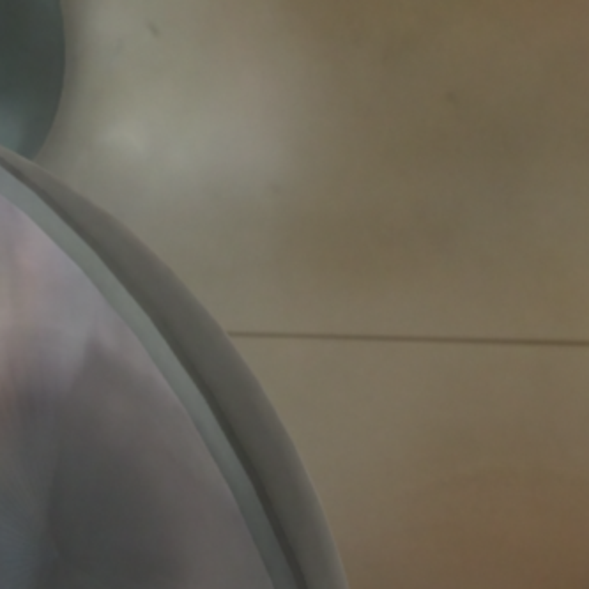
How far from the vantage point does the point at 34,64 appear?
297 millimetres

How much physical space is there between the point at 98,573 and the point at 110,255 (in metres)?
0.085

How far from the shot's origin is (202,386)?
78 millimetres

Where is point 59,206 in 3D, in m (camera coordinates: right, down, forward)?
(-0.024, -0.009, 0.084)

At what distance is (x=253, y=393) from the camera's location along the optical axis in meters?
0.090

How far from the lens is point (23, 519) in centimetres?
15.8

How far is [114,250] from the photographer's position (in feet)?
0.286

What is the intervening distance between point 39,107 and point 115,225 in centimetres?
23.5

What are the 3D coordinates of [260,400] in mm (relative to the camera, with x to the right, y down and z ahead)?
(-4, 12, 91)

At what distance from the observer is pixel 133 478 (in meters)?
0.139

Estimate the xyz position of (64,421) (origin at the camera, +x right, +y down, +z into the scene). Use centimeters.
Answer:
(-4.1, 2.3, 14.6)

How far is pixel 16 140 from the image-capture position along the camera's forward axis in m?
0.303

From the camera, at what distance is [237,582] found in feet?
0.426

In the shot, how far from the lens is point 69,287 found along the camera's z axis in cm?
13.5
